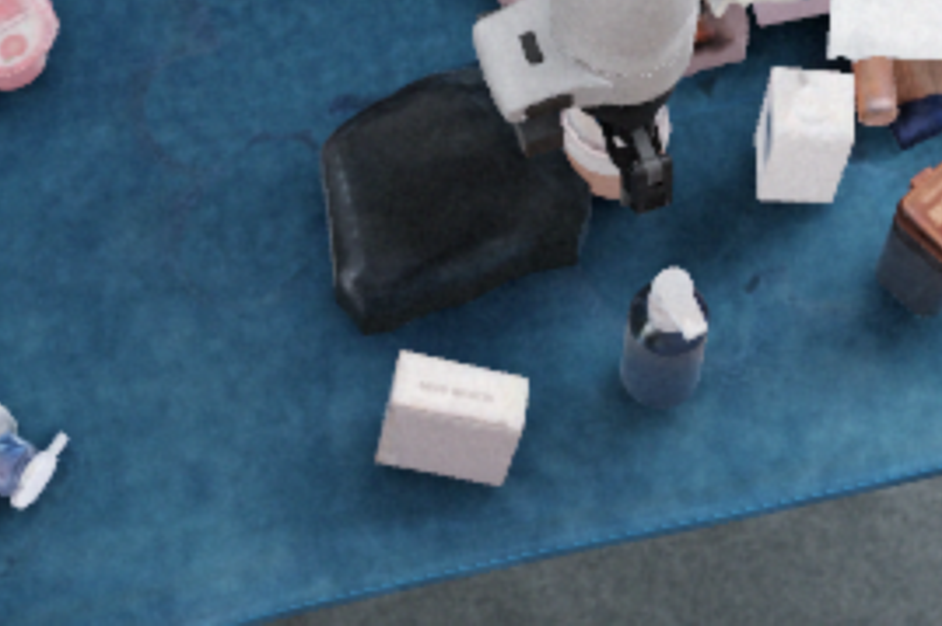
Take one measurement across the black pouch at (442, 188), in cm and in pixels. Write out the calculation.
Actual size: about 15.0 cm
Edge pixels: (406, 87), (482, 296)
Size in the image = sqrt((482 - 406)^2 + (296 - 87)^2) = 222 px
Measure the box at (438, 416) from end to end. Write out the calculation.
Actual size: about 8.6 cm
Edge pixels: (385, 405), (521, 435)
Size in the image = sqrt((521 - 385)^2 + (435 - 405)^2) = 139 px
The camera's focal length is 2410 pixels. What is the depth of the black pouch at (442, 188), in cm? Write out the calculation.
Depth = focal length * actual size / size in the image = 2410 * 15.0 / 222 = 162.8 cm
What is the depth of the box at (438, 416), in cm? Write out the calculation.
Depth = focal length * actual size / size in the image = 2410 * 8.6 / 139 = 149.1 cm
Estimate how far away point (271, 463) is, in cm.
156.3
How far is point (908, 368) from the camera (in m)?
1.61
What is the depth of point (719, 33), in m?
1.67
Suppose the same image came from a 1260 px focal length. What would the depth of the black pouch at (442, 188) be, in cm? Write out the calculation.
Depth = focal length * actual size / size in the image = 1260 * 15.0 / 222 = 85.1 cm
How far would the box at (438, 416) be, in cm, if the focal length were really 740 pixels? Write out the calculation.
Depth = focal length * actual size / size in the image = 740 * 8.6 / 139 = 45.8 cm
